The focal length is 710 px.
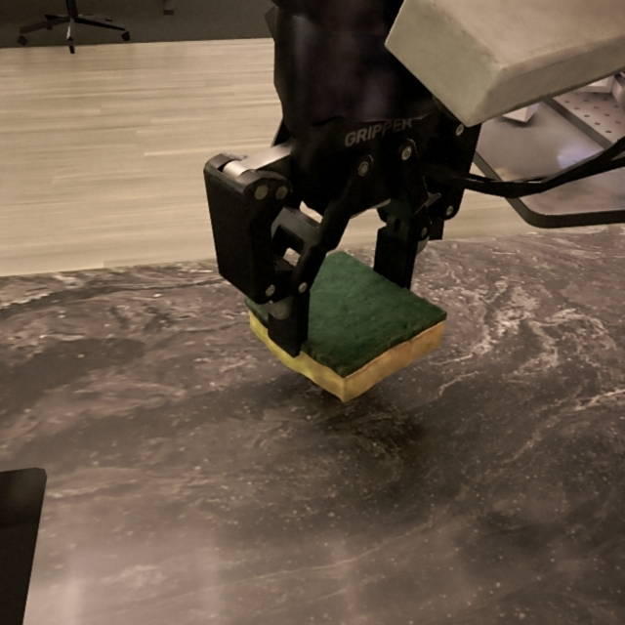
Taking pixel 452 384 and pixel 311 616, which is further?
pixel 452 384

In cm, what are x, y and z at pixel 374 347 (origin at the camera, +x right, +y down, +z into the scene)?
(2.9, 1.6, 33.0)

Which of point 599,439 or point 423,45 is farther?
point 599,439

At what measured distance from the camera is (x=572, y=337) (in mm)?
424

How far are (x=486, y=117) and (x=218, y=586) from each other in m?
0.208

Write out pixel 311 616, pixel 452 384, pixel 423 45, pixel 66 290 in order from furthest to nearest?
pixel 66 290, pixel 452 384, pixel 311 616, pixel 423 45

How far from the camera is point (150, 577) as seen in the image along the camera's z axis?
0.949ft

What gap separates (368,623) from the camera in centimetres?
27.4

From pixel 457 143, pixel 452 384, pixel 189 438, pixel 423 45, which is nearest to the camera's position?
pixel 423 45

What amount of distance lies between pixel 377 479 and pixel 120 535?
0.118 meters

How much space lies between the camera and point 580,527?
0.311 metres

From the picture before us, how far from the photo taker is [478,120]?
0.609ft

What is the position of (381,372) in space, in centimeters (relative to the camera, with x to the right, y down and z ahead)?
(3.3, 2.9, 33.9)

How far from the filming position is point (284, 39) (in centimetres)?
26.4

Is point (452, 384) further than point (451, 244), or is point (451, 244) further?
point (451, 244)

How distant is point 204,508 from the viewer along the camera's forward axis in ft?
1.044

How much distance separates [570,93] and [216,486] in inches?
30.31

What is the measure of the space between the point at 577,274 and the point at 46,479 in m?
0.355

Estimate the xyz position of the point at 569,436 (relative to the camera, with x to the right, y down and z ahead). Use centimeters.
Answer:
(13.0, 6.2, 35.7)

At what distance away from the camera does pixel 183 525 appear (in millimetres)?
310

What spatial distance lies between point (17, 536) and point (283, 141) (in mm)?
382

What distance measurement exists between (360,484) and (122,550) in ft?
0.358

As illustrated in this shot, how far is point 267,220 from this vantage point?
27.3cm
